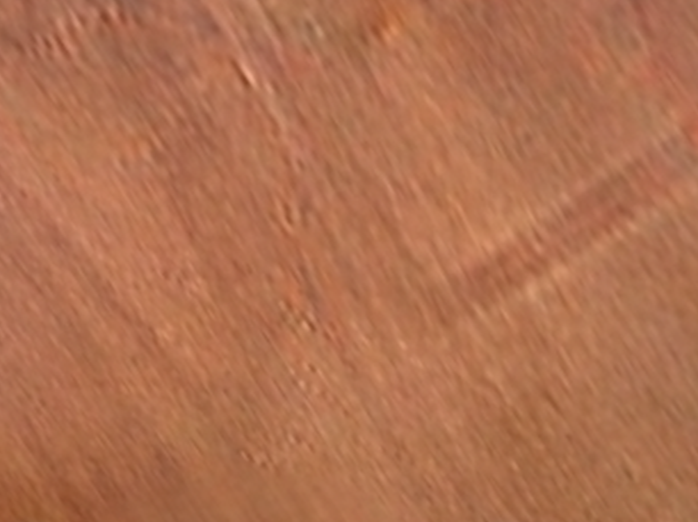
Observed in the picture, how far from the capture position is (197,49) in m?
0.228

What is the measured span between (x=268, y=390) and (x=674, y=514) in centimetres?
8.0

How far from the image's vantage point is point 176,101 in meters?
0.230

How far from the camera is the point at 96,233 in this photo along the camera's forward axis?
23.5 cm

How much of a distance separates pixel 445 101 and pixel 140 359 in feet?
0.249

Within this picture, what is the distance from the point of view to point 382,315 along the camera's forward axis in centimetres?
23.8

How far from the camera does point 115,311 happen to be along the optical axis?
238 mm

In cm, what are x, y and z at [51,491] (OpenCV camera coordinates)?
(-5.8, 4.5, 24.5)

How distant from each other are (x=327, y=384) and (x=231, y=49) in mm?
66

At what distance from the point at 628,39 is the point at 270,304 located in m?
0.082

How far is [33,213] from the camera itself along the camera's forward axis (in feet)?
0.770

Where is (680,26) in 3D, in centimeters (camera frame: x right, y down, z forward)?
(6.0, -4.2, 22.7)

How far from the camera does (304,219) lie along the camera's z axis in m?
0.234

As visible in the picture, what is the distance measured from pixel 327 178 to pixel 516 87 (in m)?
0.039

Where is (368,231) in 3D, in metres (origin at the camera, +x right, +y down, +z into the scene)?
(0.004, -0.006, 0.235)

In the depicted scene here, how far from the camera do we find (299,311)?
23.8 cm

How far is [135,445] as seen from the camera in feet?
0.798
